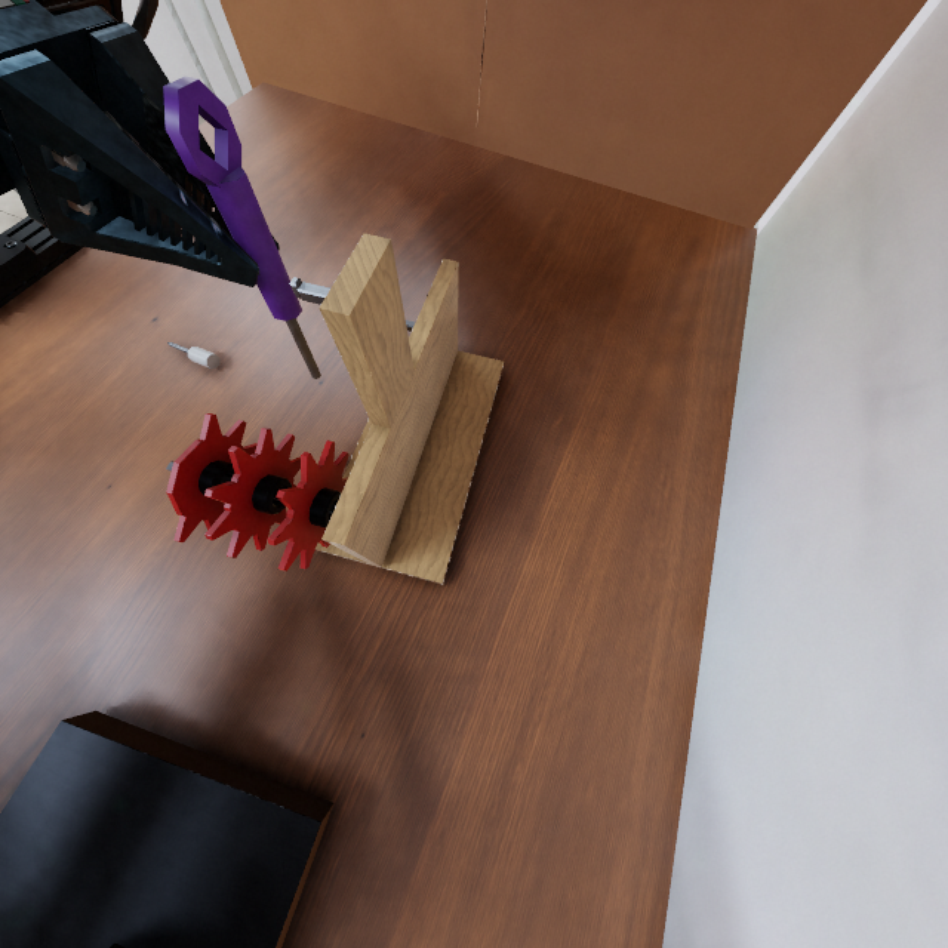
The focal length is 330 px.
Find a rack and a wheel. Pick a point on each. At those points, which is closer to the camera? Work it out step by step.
Rack: pixel (418, 431), depth: about 26.1 cm
Wheel: pixel (245, 516), depth: about 19.9 cm
Depths: 19.9 < 26.1
Answer: wheel
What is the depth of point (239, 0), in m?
0.470
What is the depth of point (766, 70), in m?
0.350
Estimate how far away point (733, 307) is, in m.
0.398
